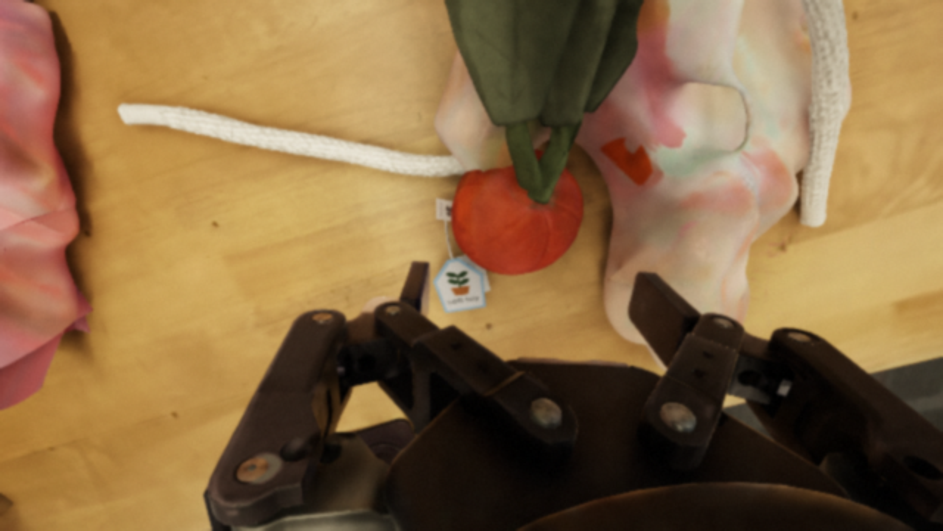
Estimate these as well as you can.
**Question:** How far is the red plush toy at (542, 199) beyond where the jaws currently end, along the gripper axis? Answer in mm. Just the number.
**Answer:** 49

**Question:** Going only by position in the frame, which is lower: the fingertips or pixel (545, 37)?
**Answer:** the fingertips

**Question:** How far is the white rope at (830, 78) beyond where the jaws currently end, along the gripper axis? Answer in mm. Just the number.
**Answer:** 48

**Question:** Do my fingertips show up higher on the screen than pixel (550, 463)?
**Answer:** yes

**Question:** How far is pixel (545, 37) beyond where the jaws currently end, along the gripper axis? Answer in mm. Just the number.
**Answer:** 35

